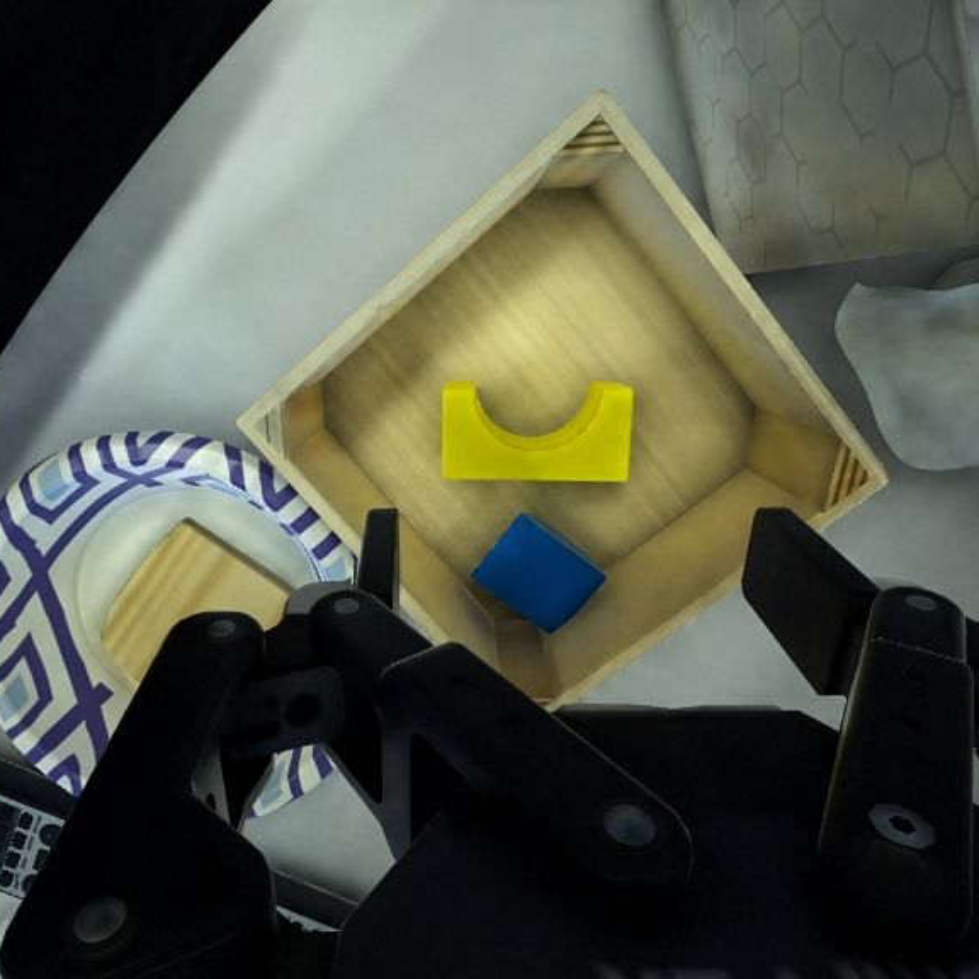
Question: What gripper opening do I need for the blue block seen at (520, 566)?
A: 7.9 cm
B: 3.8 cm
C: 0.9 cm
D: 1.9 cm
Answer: B

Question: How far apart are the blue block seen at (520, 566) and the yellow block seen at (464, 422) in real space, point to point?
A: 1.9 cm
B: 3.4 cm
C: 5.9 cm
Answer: C

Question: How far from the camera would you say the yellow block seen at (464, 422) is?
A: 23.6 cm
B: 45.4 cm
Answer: A

